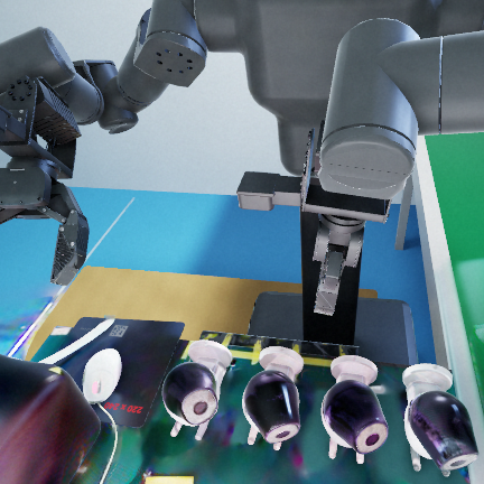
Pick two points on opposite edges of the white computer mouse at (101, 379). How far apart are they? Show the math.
True size ~ 9.3 cm
Endpoints: (101, 350), (101, 402)
Size in pixels = 402 - 350 = 52 px
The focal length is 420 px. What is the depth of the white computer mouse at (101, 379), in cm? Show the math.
Depth = focal length * true size / size in pixels = 420 * 9.3 / 52 = 75.1 cm
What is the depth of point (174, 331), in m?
0.839
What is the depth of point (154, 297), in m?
1.958
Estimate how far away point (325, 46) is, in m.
0.549
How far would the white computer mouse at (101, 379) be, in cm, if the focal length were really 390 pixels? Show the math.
Depth = focal length * true size / size in pixels = 390 * 9.3 / 52 = 69.8 cm
